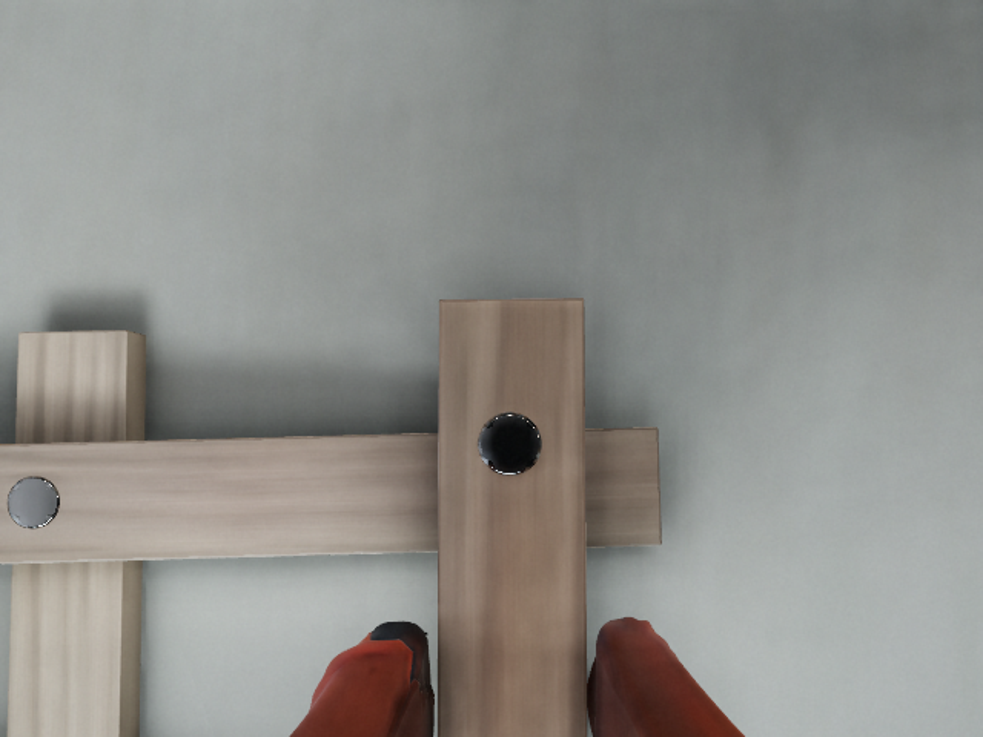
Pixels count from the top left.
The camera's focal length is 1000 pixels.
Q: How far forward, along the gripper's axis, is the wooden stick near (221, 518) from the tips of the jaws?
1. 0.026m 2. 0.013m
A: 1
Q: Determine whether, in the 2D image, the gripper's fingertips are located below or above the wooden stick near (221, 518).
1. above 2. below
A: 2
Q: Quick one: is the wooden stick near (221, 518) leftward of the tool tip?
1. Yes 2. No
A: 1
